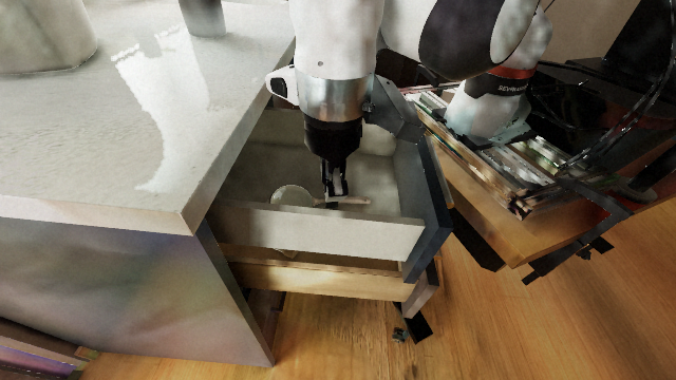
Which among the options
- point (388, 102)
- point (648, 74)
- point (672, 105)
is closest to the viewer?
point (388, 102)

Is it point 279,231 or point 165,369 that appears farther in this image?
point 165,369

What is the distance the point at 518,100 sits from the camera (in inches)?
21.49

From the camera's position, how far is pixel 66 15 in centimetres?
37.1

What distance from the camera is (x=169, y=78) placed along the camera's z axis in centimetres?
39.8

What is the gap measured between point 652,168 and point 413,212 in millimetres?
553

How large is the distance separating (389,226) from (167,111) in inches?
13.08

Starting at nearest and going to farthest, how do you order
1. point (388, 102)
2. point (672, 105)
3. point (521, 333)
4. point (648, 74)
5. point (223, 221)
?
point (388, 102) → point (223, 221) → point (672, 105) → point (648, 74) → point (521, 333)

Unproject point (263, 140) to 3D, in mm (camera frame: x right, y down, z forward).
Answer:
(-165, -109, 554)

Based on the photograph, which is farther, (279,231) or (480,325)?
(480,325)

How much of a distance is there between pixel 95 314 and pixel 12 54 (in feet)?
1.650

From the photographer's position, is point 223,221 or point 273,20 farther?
point 273,20

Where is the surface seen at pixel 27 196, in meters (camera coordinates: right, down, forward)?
(-0.273, 0.006, 0.220)

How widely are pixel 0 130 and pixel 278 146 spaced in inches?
14.51

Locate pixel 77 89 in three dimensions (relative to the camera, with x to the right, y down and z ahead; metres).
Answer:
(-0.367, -0.142, 0.352)

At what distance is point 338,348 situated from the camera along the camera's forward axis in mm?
947

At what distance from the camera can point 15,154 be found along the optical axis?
0.833 ft

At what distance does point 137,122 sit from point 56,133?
0.255 feet

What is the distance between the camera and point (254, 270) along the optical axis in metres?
0.445

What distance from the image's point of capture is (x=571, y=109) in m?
0.557

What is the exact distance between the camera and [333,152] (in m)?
0.311

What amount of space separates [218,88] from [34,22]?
0.232 meters

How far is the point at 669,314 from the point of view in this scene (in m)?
1.152
